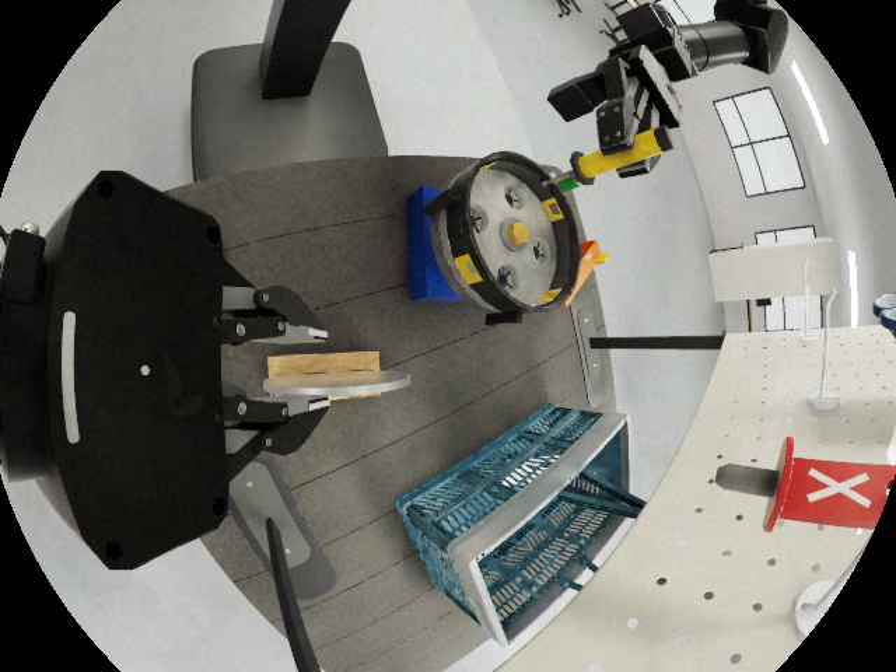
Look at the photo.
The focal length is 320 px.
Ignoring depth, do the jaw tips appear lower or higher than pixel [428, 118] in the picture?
lower

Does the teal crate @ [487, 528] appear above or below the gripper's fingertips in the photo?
below

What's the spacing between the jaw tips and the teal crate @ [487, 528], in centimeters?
approx. 22.7 cm

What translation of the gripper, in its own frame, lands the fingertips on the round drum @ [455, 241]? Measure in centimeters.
right: 7.2 cm, up: 9.7 cm, forward: 8.7 cm

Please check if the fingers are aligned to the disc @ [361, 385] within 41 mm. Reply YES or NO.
YES

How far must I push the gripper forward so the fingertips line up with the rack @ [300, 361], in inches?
approx. 4.3 in

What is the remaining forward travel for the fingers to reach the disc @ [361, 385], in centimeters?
approx. 5.2 cm

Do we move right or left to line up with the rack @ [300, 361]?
left

